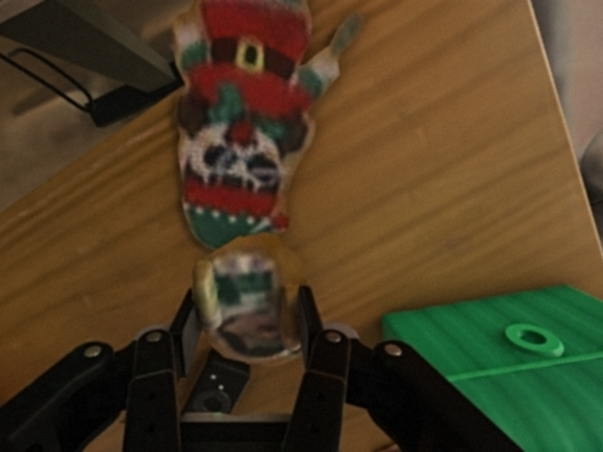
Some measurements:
Input: Which is at less depth: the small cutout located at <256, 297> or point <297, 422>?
Output: Point <297, 422>, it seems.
Input: Give me the depth of the patterned cutout located at <262, 143>.
Output: Close to 6.6 inches.
Input: Is point <180, 18> nearer to the point the photo was taken from than point <283, 377>? (yes/no)
Output: Yes.
Input: Distance of the patterned cutout located at <262, 143> relative to point <253, 190>?
Output: Around 1.1 inches, point to point.
Input: Is point <545, 80> nearer to the camera than point <232, 310>, or the other way round?
Output: Point <232, 310> is in front.
Input: So how far away from us is point <465, 122> in this picture?
Output: Looks like 7.3 inches.
